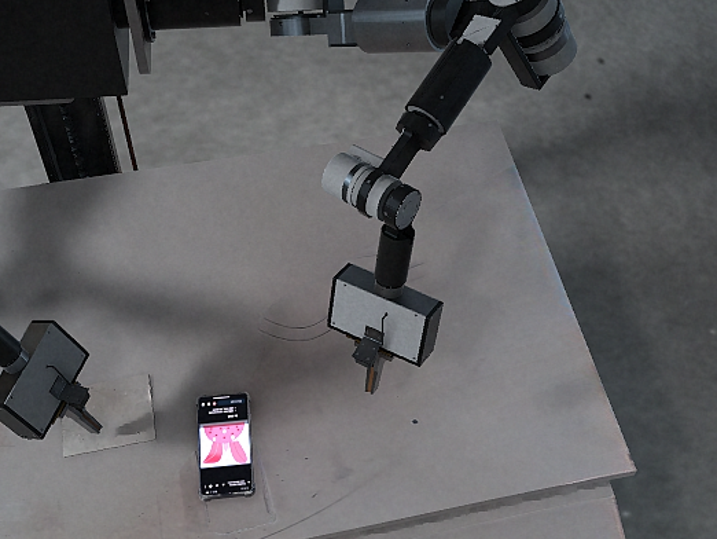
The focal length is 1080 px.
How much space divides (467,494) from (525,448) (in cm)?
11.8

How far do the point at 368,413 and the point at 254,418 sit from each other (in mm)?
172

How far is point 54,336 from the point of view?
1501 mm

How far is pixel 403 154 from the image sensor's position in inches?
52.71

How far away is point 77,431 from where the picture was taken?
5.283ft

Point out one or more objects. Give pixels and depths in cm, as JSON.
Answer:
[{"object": "black phone", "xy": [221, 424], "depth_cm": 160.7}]

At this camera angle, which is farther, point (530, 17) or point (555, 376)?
point (555, 376)

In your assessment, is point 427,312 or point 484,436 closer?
point 427,312

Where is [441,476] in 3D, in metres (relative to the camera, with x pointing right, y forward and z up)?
(0.123, 1.575, -0.305)

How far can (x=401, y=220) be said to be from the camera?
1.318 metres

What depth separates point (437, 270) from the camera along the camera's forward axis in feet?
5.901

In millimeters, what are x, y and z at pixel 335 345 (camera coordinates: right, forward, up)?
(-36, 1707, -121)

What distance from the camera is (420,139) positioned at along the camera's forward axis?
134.5cm

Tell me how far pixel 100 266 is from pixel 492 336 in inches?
25.65

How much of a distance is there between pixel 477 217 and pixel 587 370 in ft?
1.134

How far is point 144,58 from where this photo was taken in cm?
162.9

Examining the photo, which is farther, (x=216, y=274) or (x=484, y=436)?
(x=216, y=274)

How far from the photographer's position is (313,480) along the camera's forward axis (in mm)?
1569
